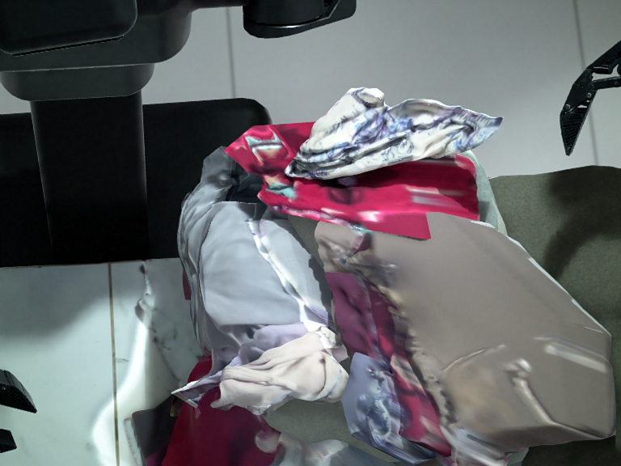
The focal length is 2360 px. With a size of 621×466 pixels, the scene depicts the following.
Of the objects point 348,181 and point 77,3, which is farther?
point 348,181

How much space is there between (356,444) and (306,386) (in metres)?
0.086

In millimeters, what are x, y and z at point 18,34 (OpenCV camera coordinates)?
(-287, -195, 2315)

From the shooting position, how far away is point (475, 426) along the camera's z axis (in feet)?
7.873

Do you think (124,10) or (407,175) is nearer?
(124,10)

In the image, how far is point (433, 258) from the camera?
2465 millimetres

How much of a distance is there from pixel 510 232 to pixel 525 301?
13.2cm

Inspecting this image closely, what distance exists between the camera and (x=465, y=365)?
2422 mm

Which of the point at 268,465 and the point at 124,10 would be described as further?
the point at 268,465

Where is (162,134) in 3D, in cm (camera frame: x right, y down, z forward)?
(-23.7, -15.7, 377.2)

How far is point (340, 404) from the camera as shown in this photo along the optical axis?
8.025 ft

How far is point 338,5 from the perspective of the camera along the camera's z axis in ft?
8.240

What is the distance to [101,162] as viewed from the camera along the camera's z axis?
3.313 m

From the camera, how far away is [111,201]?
11.310 feet

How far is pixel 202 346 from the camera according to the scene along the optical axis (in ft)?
8.333

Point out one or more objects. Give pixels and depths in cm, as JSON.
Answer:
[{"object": "brown cloth", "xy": [525, 341], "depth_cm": 243.9}, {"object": "printed cloth", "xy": [349, 129], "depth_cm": 248.0}, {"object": "cream garment", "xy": [270, 387], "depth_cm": 241.1}, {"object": "grey garment", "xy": [257, 266], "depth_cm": 246.2}]

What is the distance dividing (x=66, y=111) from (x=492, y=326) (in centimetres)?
91.2

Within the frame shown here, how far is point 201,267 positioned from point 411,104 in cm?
28.1
